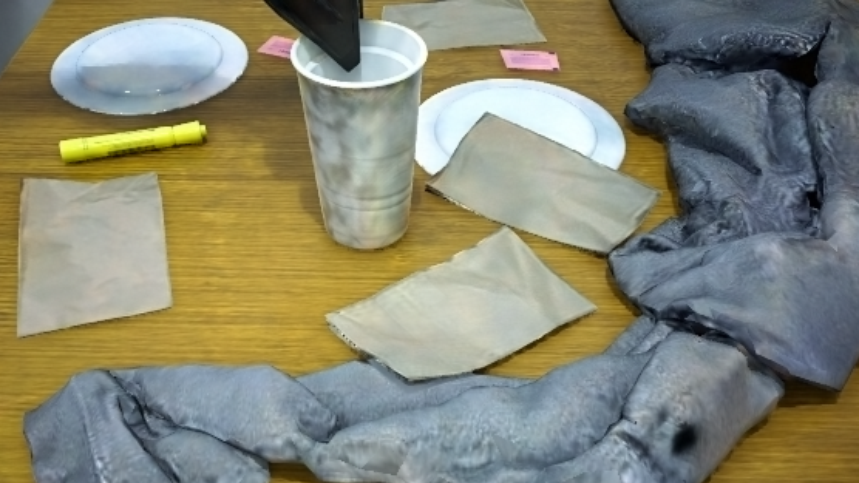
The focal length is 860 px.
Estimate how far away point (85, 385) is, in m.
0.502
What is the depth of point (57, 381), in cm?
55.1
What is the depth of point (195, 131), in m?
0.734
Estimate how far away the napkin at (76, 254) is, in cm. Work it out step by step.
Actual size ≈ 10.7 cm
Opposite edges: (18, 257), (166, 250)
Size in pixels = √((166 − 18)² + (257 − 250)²) = 148 px
Distance = focal length × actual size ÷ size in pixels = 860 × 10.7 ÷ 148 = 62.2 cm
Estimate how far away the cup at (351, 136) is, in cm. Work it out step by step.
Actual size ≈ 7.4 cm
Opposite edges: (310, 145), (416, 124)
Size in pixels = √((416 − 310)² + (145 − 124)²) = 108 px
Distance = focal length × actual size ÷ size in pixels = 860 × 7.4 ÷ 108 = 58.9 cm
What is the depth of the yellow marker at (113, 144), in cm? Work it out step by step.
Actual size ≈ 9.3 cm
Opposite edges: (60, 152), (174, 135)
Size in pixels = √((174 − 60)² + (152 − 135)²) = 115 px
Distance = focal length × actual size ÷ size in pixels = 860 × 9.3 ÷ 115 = 69.5 cm
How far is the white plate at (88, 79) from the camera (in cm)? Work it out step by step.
Actual size ≈ 18.8 cm
Opposite edges: (51, 75), (248, 57)
Size in pixels = √((248 − 51)² + (75 − 57)²) = 198 px
Distance = focal length × actual size ÷ size in pixels = 860 × 18.8 ÷ 198 = 81.7 cm
